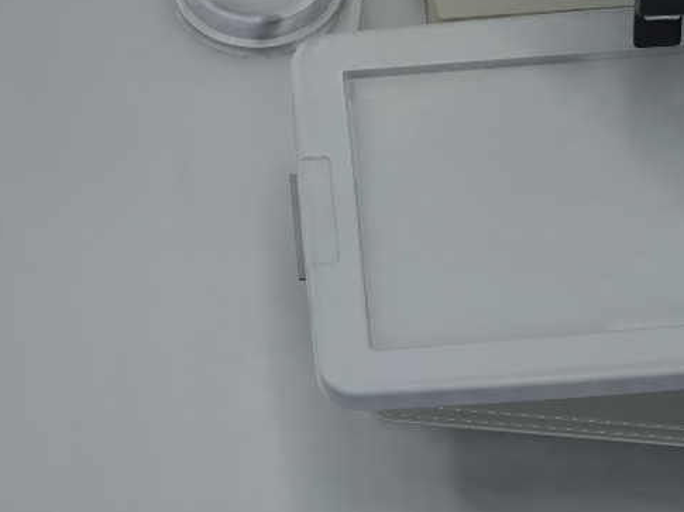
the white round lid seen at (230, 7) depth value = 8.5 ft
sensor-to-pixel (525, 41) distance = 8.0 ft
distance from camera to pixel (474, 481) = 8.0 ft
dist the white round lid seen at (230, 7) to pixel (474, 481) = 1.0 ft
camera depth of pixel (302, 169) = 7.9 ft
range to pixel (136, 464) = 8.0 ft
